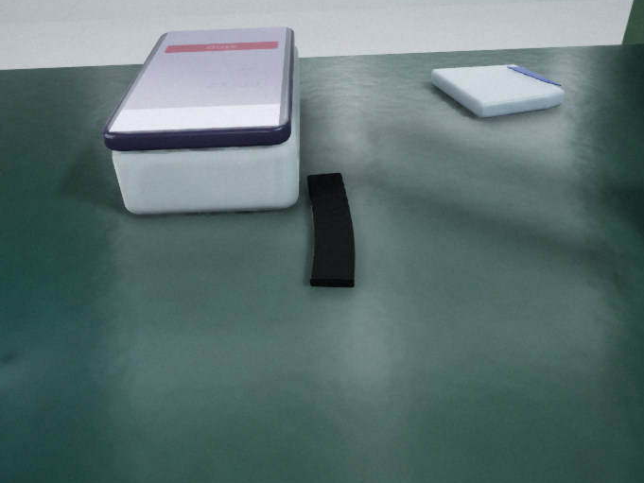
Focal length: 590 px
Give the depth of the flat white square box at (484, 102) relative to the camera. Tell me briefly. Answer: The camera is 318 mm from the flat white square box at (484, 102).
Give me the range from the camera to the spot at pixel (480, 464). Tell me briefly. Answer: Roughly 156 mm.
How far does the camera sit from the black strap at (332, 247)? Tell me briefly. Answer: 227 mm or so.
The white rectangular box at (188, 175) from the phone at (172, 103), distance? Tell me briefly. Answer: Best guess: 35 mm.
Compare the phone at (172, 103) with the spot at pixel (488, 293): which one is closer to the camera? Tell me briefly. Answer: Looks like the spot at pixel (488, 293).
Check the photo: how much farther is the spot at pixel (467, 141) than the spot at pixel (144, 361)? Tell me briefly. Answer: About 115 mm further away.
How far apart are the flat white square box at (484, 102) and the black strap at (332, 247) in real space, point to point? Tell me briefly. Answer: Looks like 145 mm.
